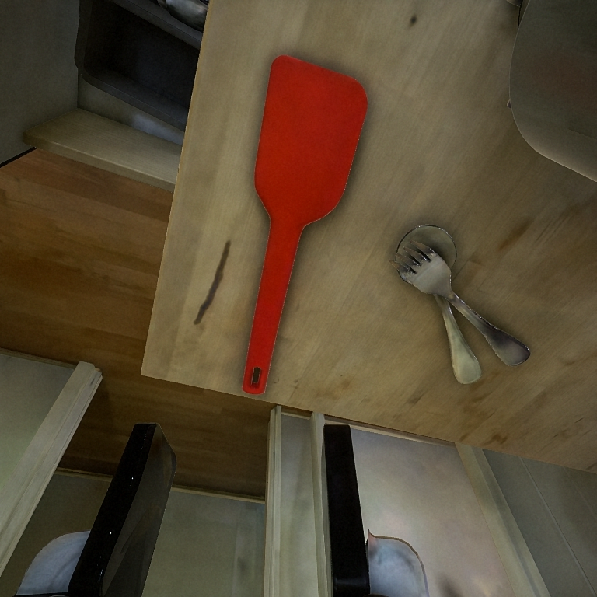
The lateral move that lines the hand up with the silver fork at x=436, y=280 is 11.6 centimetres to the right.
From the look of it, the silver fork at x=436, y=280 is 26.8 centimetres from the camera.
In the photo, the silver spoon at x=459, y=358 is found to the right of the gripper.
In the pointing direction, the distance still to close between the jaws and pixel x=79, y=121 is 31.6 centimetres.
The distance separating the red spatula at x=319, y=117 from the fingertips is 17.0 centimetres.
